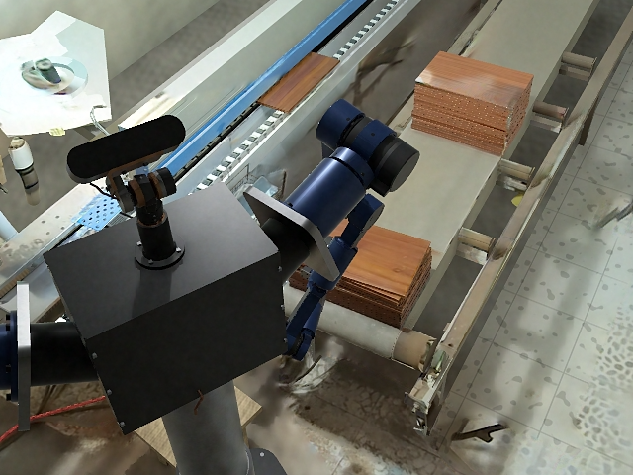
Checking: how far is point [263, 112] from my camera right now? 253 cm
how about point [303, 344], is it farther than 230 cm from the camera no
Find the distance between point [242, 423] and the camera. 234 cm
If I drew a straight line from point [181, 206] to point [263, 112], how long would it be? 150 cm
